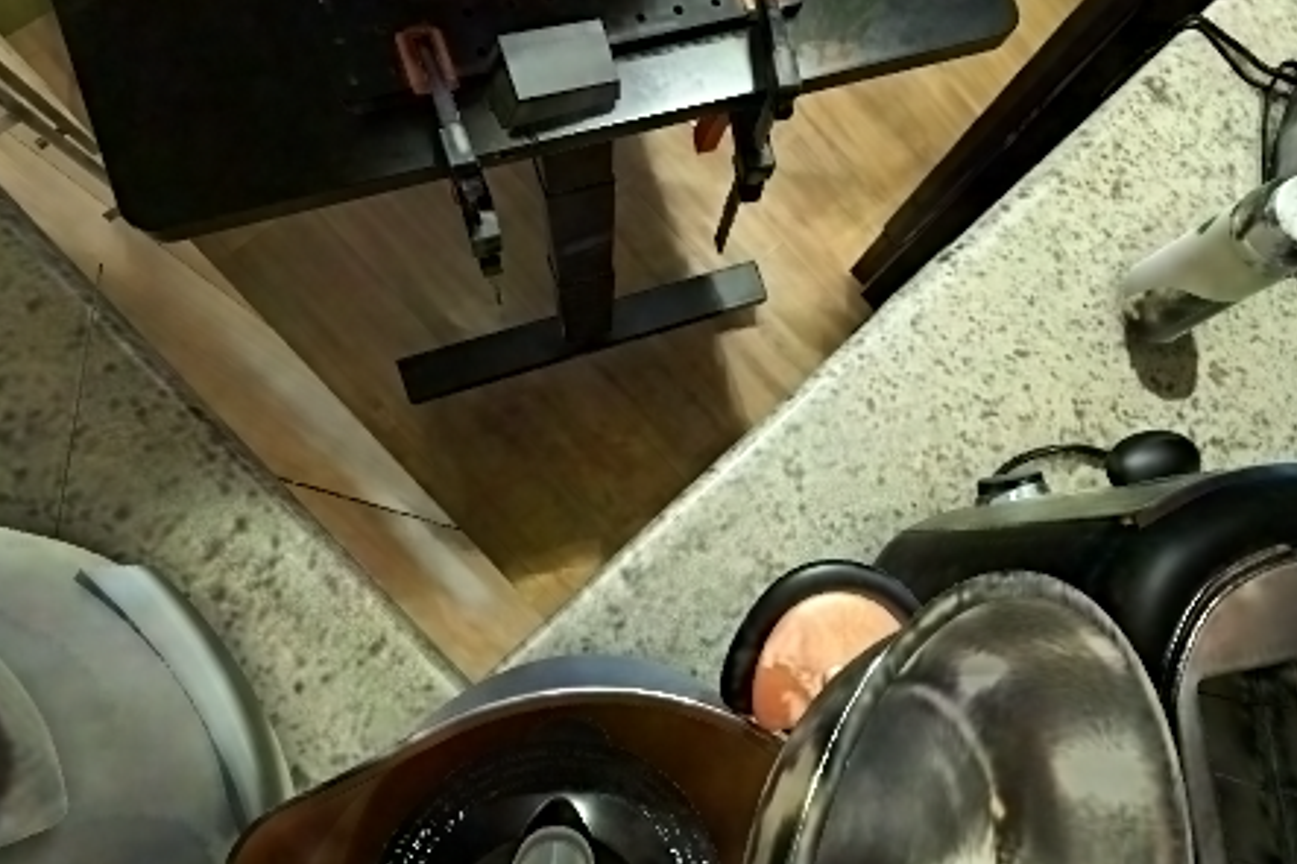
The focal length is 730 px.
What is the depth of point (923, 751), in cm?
15.2
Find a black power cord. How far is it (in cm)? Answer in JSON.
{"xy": [1172, 33], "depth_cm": 49.1}
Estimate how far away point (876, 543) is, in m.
0.399
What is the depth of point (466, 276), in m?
1.284
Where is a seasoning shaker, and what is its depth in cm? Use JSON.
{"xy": [1210, 279], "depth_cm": 38.6}
